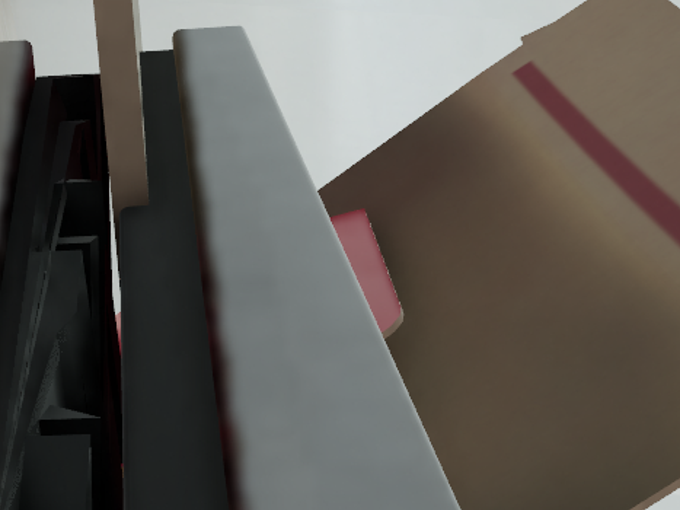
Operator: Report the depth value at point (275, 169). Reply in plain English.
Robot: That's 64 mm.
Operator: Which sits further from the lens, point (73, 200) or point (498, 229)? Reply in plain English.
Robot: It would be point (498, 229).
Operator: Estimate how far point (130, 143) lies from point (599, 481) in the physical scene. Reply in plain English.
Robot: Close to 208 mm.
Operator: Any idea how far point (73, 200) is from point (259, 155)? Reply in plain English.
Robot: Just about 8 mm.
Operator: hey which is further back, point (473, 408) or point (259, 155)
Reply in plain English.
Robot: Probably point (473, 408).
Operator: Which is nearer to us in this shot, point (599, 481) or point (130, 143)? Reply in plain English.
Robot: The nearer one is point (130, 143).
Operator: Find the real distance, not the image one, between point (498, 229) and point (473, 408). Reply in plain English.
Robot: The distance is about 73 mm.
